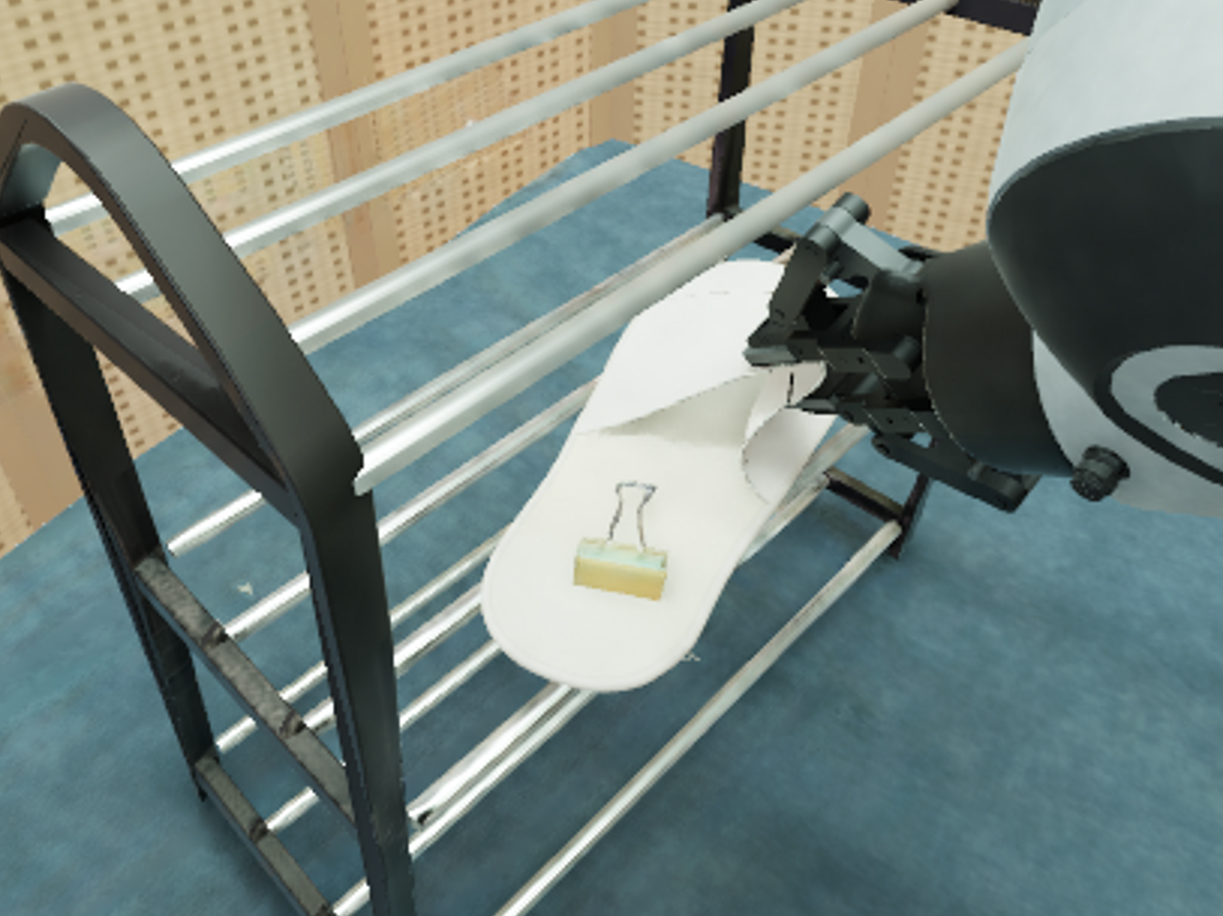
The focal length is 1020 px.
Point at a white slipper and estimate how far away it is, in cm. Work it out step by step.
Pixel: (662, 397)
Edge pixels: (577, 422), (761, 528)
Apparent size = sqrt((761 - 577)^2 + (528 - 422)^2) = 212 px
Real size ≈ 9.2 cm
Depth = focal length * real size / apparent size = 1020 * 9.2 / 212 = 44.3 cm
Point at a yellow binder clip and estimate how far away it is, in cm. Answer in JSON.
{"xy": [596, 572], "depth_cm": 37.9}
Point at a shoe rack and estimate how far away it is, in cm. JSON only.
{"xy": [301, 430], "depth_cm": 23.5}
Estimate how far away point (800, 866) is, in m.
0.530
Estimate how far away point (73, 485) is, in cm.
111.7
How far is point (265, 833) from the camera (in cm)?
51.5
